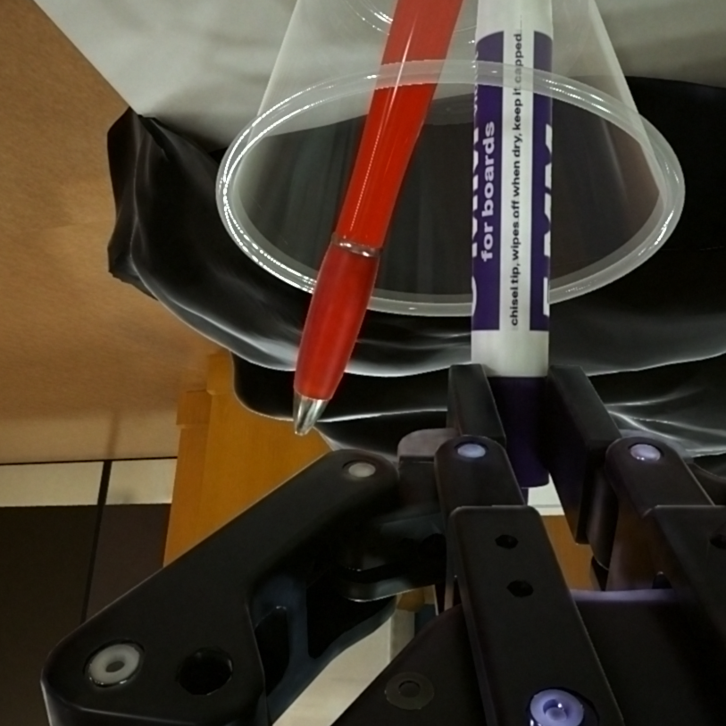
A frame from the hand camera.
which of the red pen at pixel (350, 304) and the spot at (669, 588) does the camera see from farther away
The farther one is the red pen at pixel (350, 304).
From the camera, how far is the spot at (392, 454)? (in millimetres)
About 496 mm from the camera.
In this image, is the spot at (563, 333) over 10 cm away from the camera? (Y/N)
Y
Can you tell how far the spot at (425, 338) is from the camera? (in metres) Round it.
It's 0.23 m away.
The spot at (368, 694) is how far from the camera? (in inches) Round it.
The depth is 3 in.
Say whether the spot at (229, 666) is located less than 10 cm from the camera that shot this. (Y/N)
Y
